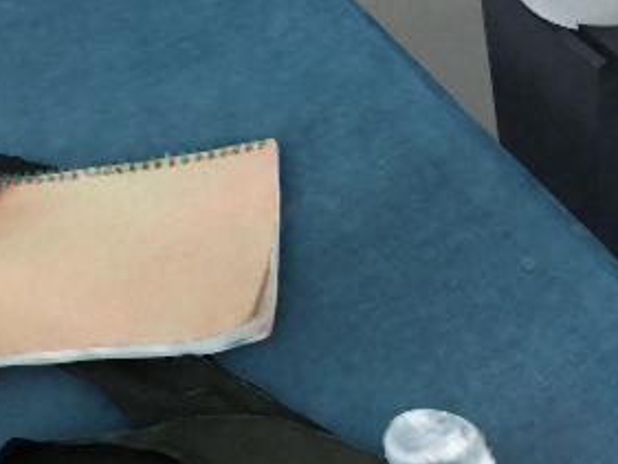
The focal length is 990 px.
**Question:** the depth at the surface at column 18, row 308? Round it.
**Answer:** 0.65 m

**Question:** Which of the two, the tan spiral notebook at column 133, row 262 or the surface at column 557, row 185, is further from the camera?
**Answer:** The surface at column 557, row 185

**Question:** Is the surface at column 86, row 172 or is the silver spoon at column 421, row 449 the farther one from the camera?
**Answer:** The surface at column 86, row 172

